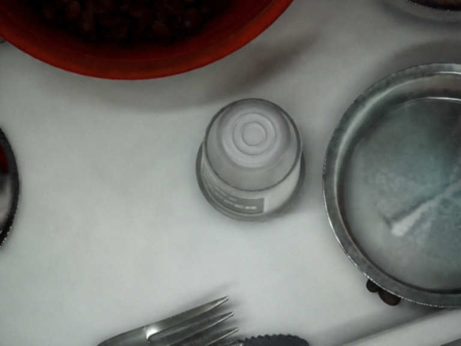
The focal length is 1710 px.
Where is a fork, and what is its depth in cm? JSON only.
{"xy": [138, 335], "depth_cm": 70.6}
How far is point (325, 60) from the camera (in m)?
0.730
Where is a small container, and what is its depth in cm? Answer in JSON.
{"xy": [245, 168], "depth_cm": 65.0}
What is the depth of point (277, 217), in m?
0.718
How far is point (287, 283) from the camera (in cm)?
71.3
